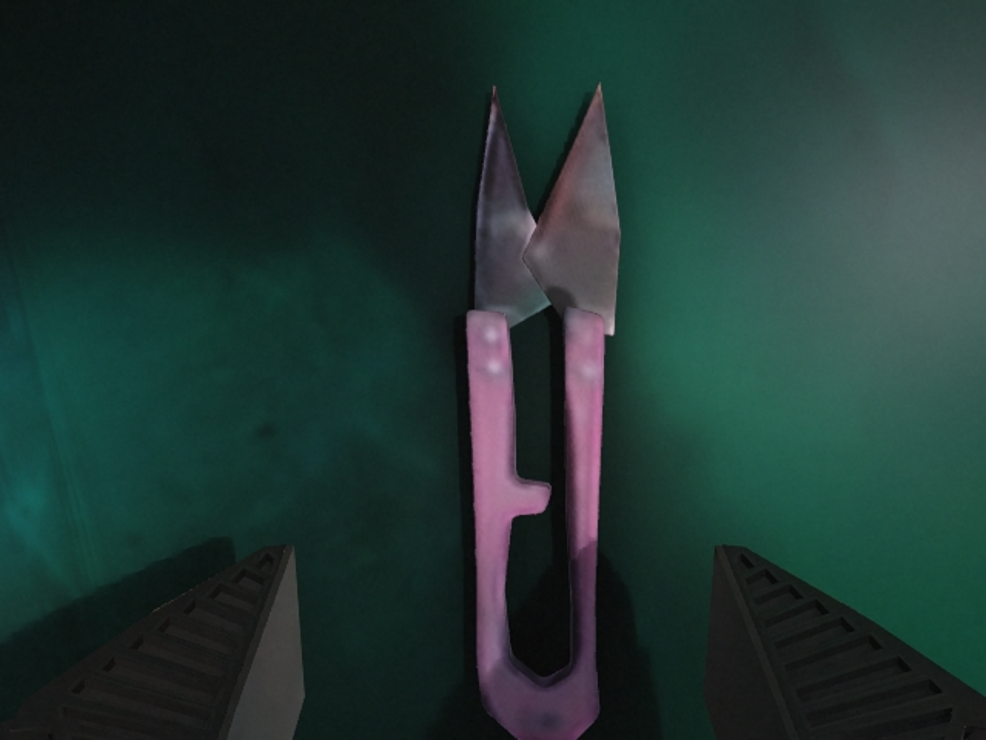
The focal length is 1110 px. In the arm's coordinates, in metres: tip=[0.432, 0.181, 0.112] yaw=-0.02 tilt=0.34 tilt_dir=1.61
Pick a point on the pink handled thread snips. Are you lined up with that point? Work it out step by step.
Pink handled thread snips: at (544, 264)
Going straight down, the gripper lands at: (505, 566)
Offset right in the picture ≈ 0.007 m
Offset up in the picture ≈ 0.055 m
Picture right, in the arm's axes = (cos(yaw), sin(yaw)) = (cos(-0.02), sin(-0.02)) = (1.000, -0.020)
Picture up, in the arm's axes = (-sin(yaw), cos(yaw)) = (0.020, 1.000)
Move = offset right * picture right + offset up * picture up = 0.007 * (1.000, -0.020) + 0.055 * (0.020, 1.000) = (0.008, 0.055) m
New position = tip + move = (0.432, 0.181) + (0.008, 0.055) = (0.440, 0.236) m
Length of the move = sqrt(0.008^2 + 0.055^2) = 0.056 m
Lined up (within 0.02 m)? 0.056 >= 0.02, so no
